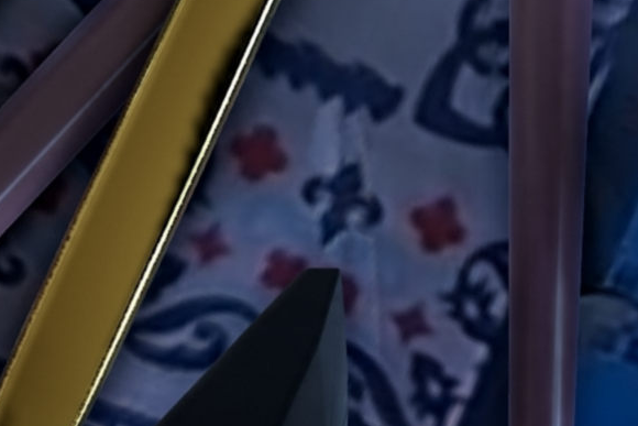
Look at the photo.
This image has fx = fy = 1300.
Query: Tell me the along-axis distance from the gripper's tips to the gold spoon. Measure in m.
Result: 0.016 meters
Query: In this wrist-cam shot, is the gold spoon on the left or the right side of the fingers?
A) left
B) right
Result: A
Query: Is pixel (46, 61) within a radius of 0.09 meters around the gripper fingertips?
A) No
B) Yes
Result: B
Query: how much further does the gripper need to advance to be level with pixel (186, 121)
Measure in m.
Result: 0.013 meters
